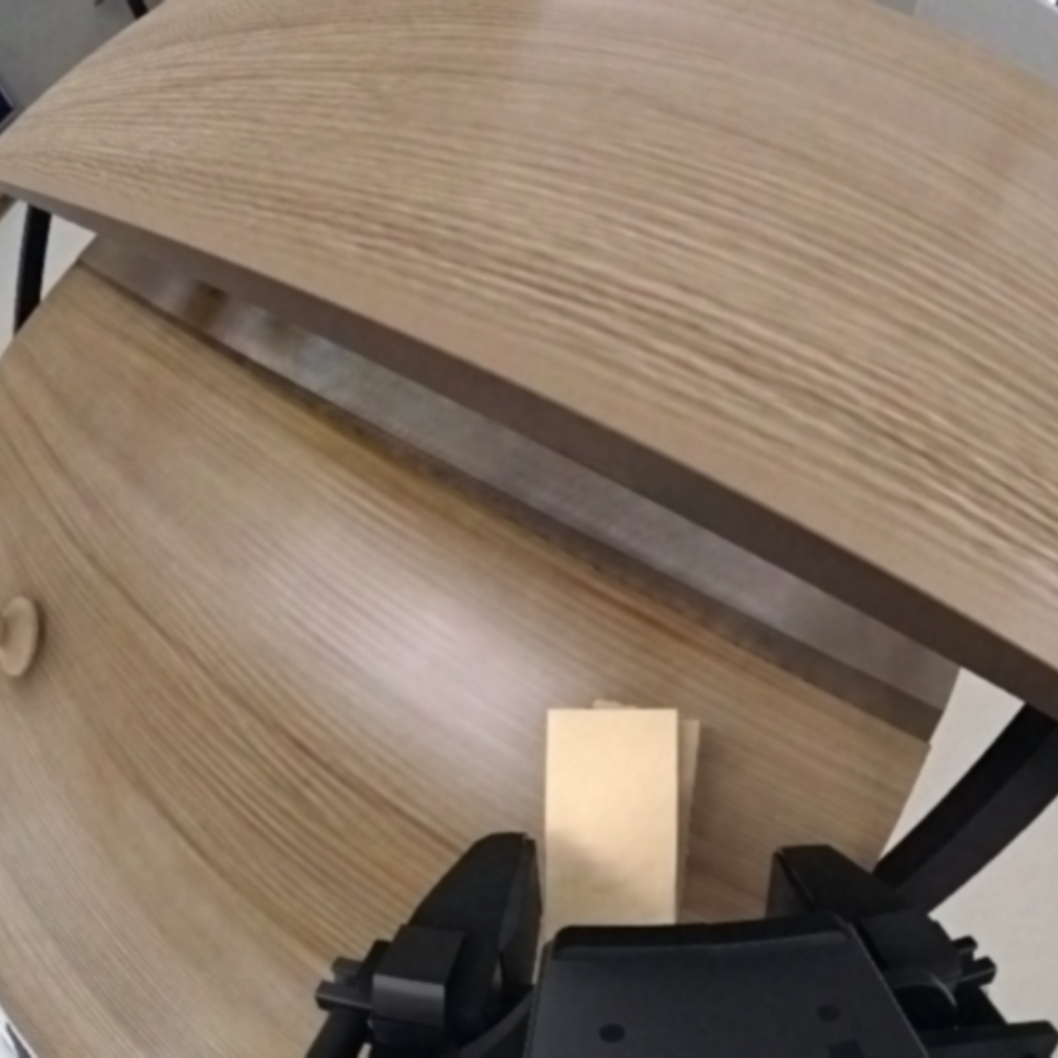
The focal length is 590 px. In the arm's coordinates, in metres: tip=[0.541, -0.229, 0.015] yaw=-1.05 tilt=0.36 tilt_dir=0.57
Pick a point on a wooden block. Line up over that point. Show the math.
Wooden block: pixel (590, 803)
Spot straight below the gripper: (650, 863)
Gap right in the image ≈ -0.014 m
Gap up in the image ≈ 0.014 m
Image right, in the arm's axes = (cos(yaw), sin(yaw)) = (cos(-1.05), sin(-1.05)) = (0.498, -0.867)
Image up, in the arm's axes = (-sin(yaw), cos(yaw)) = (0.867, 0.498)
Move = gap right × image right + gap up × image up = -0.014 × (0.498, -0.867) + 0.014 × (0.867, 0.498) = (0.005, 0.019) m
Goal = tip + move = (0.541, -0.229) + (0.005, 0.019) = (0.546, -0.210) m
Length of the move = √(0.005² + 0.019²) = 0.01965 m
Already lined up (within 0.02 m)? 0.01965 < 0.02, so yes
